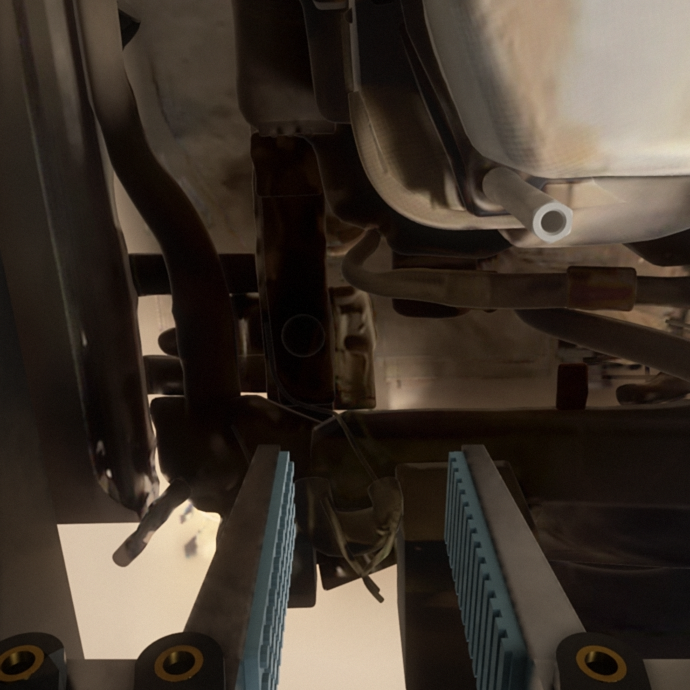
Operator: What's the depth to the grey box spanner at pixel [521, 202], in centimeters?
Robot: 22.8 centimetres.
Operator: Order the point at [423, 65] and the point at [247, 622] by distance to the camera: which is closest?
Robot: The point at [247, 622].
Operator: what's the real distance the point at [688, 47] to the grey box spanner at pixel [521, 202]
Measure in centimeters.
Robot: 6.1 centimetres.
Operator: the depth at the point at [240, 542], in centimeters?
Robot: 12.4 centimetres.
